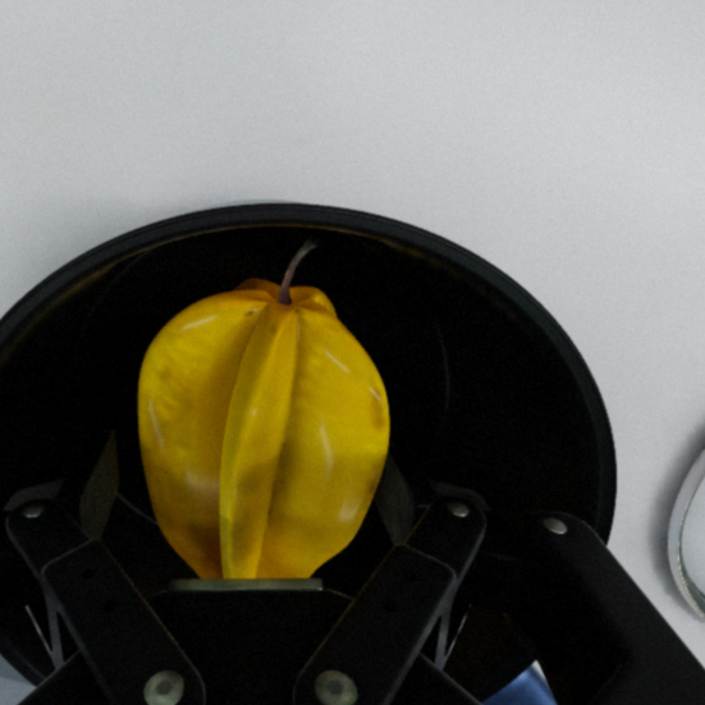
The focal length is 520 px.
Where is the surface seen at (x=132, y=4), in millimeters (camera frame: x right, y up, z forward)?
(-71, 110, 153)

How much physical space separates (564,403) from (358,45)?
0.415 ft

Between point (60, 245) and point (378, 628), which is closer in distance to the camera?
point (378, 628)

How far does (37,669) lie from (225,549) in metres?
0.067

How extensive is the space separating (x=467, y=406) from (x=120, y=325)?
13.7cm

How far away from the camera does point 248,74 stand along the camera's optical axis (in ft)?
0.553

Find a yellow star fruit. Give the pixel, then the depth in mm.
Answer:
(213, 429), 154 mm

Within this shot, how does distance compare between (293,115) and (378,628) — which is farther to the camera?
(293,115)

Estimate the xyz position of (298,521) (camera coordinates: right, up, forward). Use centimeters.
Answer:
(-2.0, -5.4, 16.5)

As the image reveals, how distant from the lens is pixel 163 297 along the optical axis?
0.185 m

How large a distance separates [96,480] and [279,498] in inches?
2.32

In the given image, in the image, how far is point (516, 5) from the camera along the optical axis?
18.2 cm

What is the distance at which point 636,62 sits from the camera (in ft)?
0.647

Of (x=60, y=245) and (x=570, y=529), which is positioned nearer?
(x=570, y=529)

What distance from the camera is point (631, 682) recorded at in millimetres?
91

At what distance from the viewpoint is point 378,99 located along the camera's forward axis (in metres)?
0.181

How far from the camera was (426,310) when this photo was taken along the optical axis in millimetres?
210

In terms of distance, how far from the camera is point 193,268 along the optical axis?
18.4 centimetres
